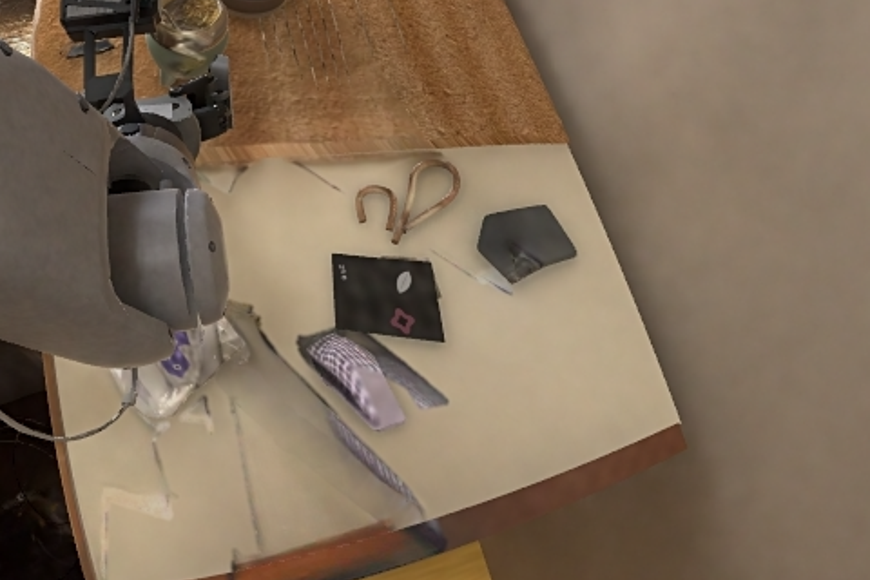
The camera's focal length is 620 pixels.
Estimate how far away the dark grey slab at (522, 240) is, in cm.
65.7
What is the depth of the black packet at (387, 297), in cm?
57.9
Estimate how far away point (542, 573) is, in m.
0.95
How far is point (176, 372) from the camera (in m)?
0.45
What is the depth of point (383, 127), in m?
0.64
